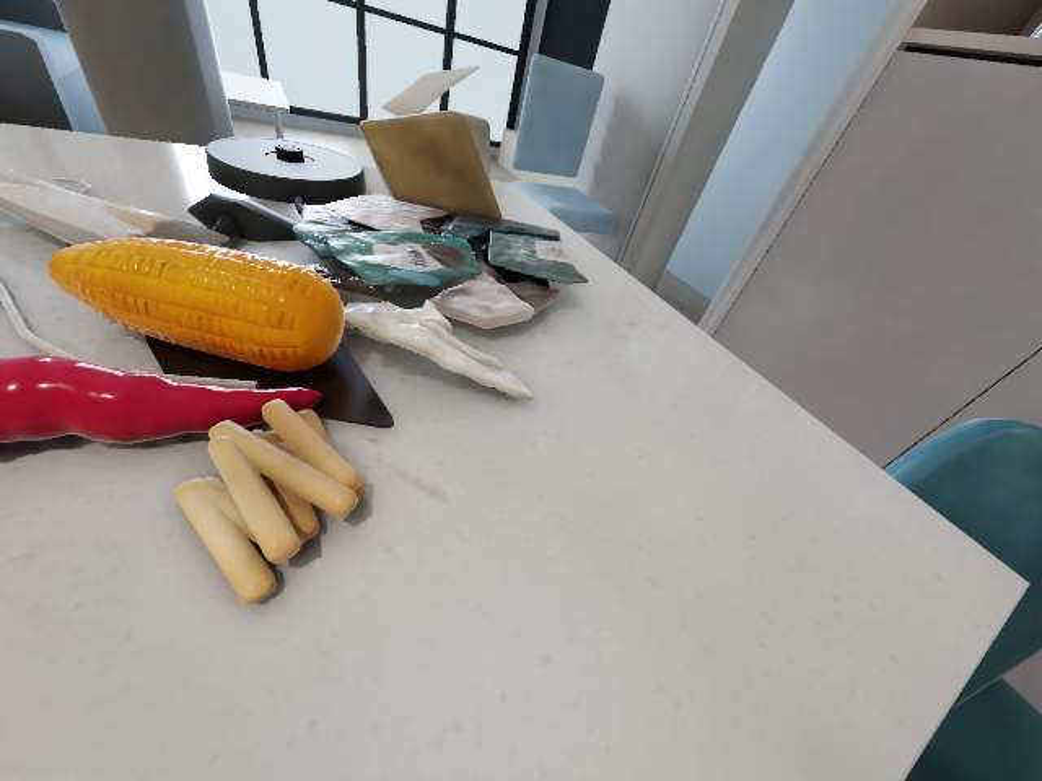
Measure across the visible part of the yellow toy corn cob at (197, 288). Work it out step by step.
Actual size ≈ 4.3 cm
Opposite edges: (183, 346), (208, 246)
Size in pixels = √((208 - 183)² + (346 - 246)²) = 103 px
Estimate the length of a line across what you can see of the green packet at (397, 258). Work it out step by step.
Actual size ≈ 9.1 cm
Opposite edges: (335, 258), (475, 258)
Size in pixels = 475 - 335 = 140 px
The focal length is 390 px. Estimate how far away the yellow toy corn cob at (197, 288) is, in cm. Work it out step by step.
Depth = focal length · actual size / size in pixels = 390 · 4.3 / 103 = 16.3 cm
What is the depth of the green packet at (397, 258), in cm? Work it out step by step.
Depth = focal length · actual size / size in pixels = 390 · 9.1 / 140 = 25.4 cm
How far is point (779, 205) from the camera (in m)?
0.89
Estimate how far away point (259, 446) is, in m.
0.13
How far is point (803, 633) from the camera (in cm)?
14.4
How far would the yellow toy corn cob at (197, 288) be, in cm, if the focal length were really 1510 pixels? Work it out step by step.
Depth = focal length · actual size / size in pixels = 1510 · 4.3 / 103 = 63.0 cm
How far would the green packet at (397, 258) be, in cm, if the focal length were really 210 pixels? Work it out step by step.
Depth = focal length · actual size / size in pixels = 210 · 9.1 / 140 = 13.7 cm
